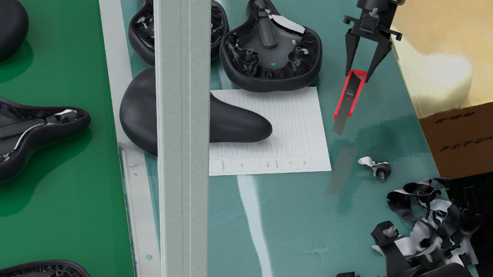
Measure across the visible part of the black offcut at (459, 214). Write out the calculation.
True span ≈ 6.2 cm
Edge pixels: (449, 207), (478, 227)
Span in pixels = √((478 − 449)² + (227 − 207)²) = 35 px
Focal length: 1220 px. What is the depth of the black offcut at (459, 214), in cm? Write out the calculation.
Depth = focal length × true span ÷ span in pixels = 1220 × 6.2 ÷ 35 = 216.1 cm
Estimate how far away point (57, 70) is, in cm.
227.7
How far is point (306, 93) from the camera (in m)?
2.250
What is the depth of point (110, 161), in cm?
211.9
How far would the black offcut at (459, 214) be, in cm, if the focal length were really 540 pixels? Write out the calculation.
Depth = focal length × true span ÷ span in pixels = 540 × 6.2 ÷ 35 = 95.7 cm
